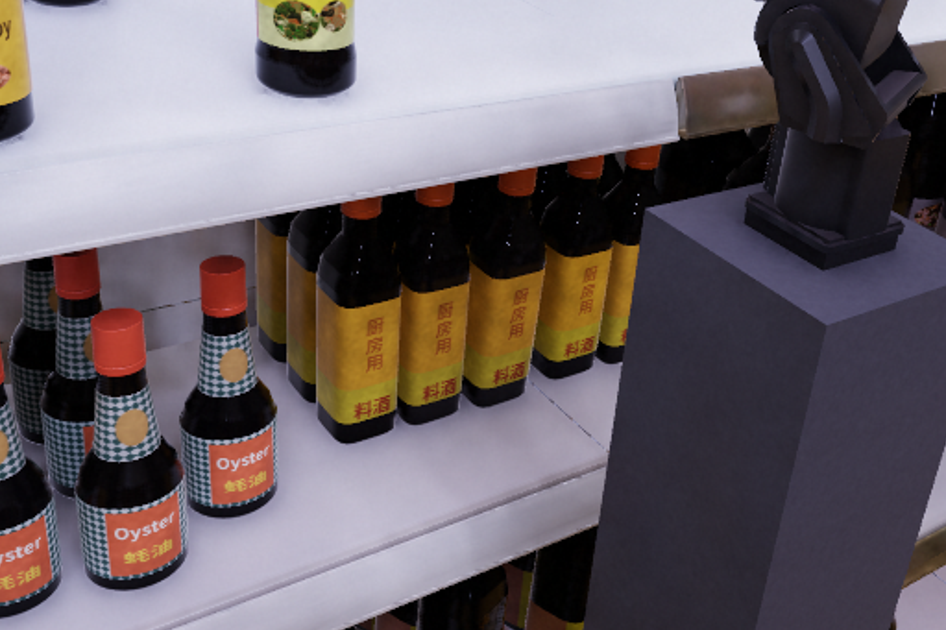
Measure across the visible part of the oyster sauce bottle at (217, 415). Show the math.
Actual size ~ 7.0 cm
Opposite edges: (179, 417), (276, 413)
Size in the image = sqrt((276 - 179)**2 + (417 - 413)**2) = 97 px
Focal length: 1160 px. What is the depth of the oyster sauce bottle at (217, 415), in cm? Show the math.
Distance from the camera = focal length * actual size / size in the image = 1160 * 7.0 / 97 = 83.7 cm
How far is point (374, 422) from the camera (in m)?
0.996
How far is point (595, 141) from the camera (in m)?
0.821
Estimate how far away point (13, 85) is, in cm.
61.4
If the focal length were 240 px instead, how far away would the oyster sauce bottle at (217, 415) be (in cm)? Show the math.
Distance from the camera = focal length * actual size / size in the image = 240 * 7.0 / 97 = 17.3 cm
